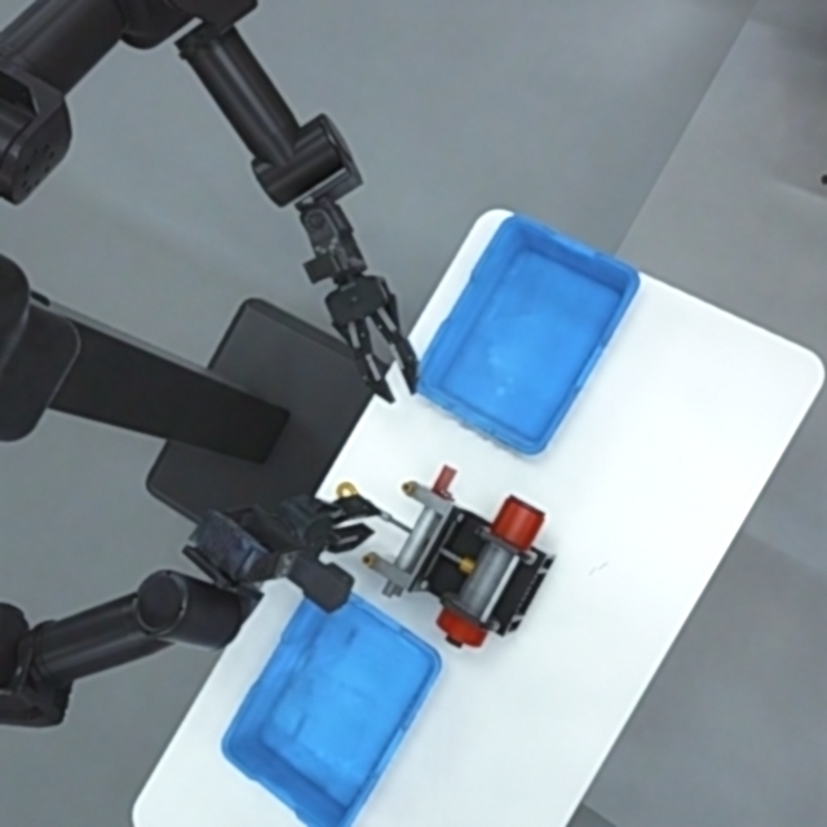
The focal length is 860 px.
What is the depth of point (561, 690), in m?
1.274
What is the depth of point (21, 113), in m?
0.856
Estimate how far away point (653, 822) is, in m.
1.884
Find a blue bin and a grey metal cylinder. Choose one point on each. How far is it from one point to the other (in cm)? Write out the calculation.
Blue bin: at (521, 393), depth ≈ 136.9 cm
Grey metal cylinder: at (415, 539), depth ≈ 119.1 cm
Offset in the image plane ≈ 26.5 cm
Depth offset = 136.9 − 119.1 = 17.8 cm
Straight-line distance = √(offset in the image plane² + depth offset²) = √(26.5² + 17.8²) = 31.9 cm
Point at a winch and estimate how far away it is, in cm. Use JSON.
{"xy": [495, 592], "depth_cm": 113.6}
